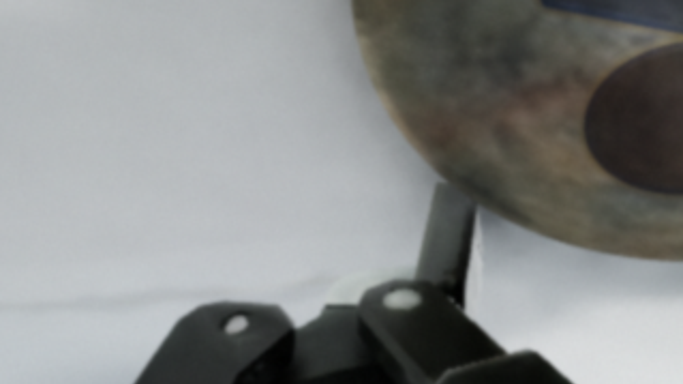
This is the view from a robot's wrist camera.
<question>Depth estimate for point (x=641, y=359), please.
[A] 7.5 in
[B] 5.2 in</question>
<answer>A</answer>
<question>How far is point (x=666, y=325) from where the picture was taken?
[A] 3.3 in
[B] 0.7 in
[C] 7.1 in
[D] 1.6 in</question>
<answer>C</answer>
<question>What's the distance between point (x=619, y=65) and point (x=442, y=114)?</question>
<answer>1.0 in</answer>
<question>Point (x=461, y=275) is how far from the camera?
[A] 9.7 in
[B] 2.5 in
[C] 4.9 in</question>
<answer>C</answer>
